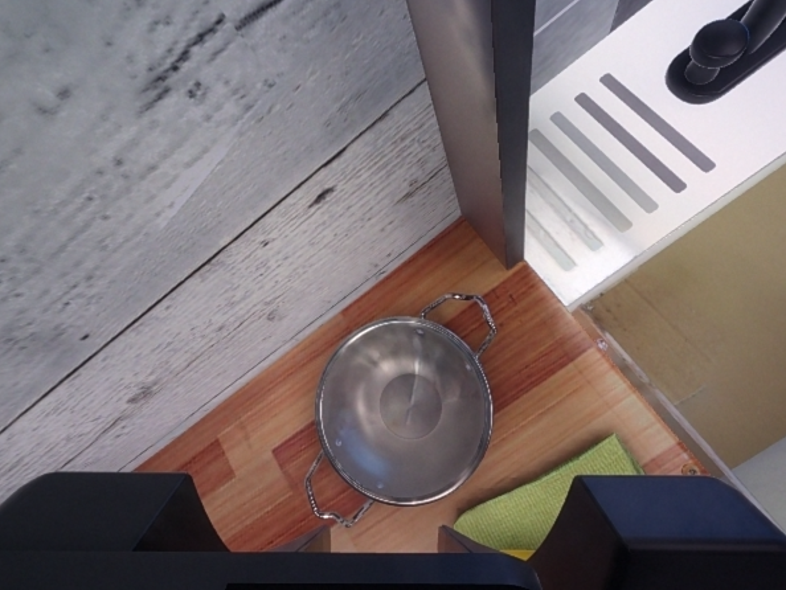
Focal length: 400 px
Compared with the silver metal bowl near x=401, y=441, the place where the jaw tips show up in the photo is lower.
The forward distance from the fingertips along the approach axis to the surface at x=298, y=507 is 7.8 cm.
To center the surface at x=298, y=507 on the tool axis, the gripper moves 5.4 cm to the left and 7.2 cm down.
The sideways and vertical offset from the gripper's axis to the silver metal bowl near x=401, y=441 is 0.9 cm to the right and 2.7 cm down.
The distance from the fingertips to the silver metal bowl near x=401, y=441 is 8.9 cm.
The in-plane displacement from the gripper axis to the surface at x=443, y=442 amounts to 3.3 cm to the right and 2.2 cm down.
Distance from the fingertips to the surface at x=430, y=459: 8.1 cm.
